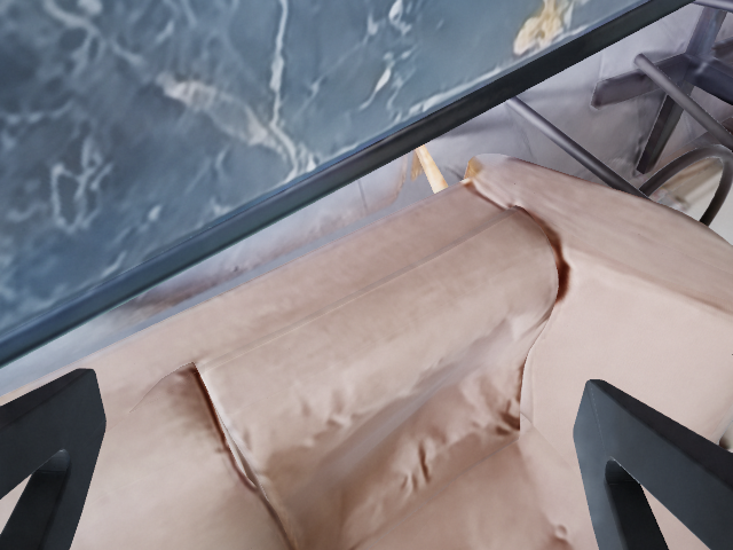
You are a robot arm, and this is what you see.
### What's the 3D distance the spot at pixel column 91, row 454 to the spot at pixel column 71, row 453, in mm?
About 8 millimeters

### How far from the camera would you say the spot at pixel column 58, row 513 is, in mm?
About 99 millimeters

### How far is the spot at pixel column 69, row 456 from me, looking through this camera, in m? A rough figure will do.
About 0.10 meters

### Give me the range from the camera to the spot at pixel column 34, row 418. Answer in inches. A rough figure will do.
About 4 inches

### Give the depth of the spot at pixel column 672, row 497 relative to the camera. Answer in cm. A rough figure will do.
About 8 centimeters

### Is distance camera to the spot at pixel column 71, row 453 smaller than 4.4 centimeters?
No

